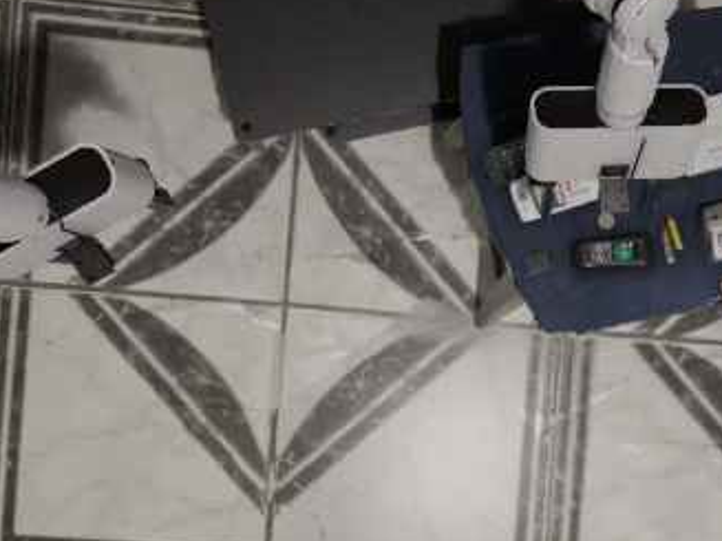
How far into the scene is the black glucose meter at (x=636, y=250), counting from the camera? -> 147 centimetres
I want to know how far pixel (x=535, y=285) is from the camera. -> 149 centimetres
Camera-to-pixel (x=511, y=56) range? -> 153 centimetres
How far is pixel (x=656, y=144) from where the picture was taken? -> 116 centimetres
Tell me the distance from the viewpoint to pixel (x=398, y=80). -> 181 centimetres
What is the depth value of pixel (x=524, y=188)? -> 149 centimetres
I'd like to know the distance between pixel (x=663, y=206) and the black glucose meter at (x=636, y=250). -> 7 centimetres
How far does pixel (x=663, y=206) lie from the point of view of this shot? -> 149 centimetres
